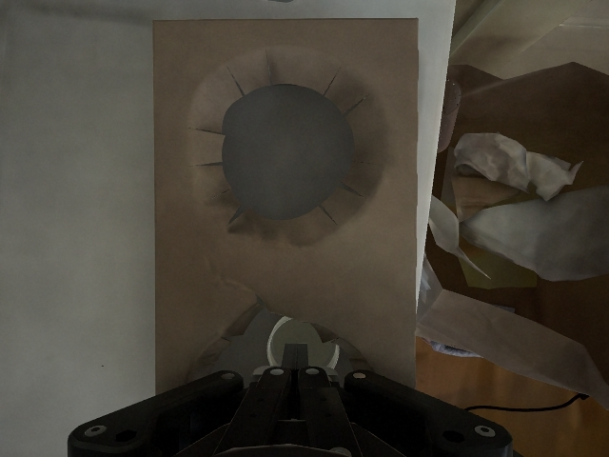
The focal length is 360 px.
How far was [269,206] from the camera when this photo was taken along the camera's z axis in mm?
224

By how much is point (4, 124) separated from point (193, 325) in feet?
0.616

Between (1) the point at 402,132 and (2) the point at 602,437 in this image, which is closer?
(1) the point at 402,132

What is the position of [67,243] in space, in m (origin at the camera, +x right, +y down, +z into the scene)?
(-0.147, 0.009, 0.225)

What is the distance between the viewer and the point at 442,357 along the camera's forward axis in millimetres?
1203

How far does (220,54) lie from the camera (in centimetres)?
14.7

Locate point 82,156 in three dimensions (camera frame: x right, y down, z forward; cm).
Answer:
(-13.7, -4.4, 22.4)

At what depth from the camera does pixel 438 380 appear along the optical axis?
120.7cm

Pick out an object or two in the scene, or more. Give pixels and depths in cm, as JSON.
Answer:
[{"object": "crumpled tissue", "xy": [494, 155], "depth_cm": 42.8}, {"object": "white paper", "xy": [560, 229], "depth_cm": 40.2}]

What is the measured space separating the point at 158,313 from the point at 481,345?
1.208 feet

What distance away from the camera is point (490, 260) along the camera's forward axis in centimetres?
50.9

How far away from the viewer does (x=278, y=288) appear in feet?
0.488

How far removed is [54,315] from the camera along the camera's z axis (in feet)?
0.740

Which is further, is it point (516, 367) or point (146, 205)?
point (516, 367)

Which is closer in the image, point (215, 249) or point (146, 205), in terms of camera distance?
point (215, 249)

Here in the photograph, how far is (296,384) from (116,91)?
199 millimetres

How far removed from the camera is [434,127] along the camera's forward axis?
8.86 inches

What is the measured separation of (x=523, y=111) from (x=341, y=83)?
0.388 meters
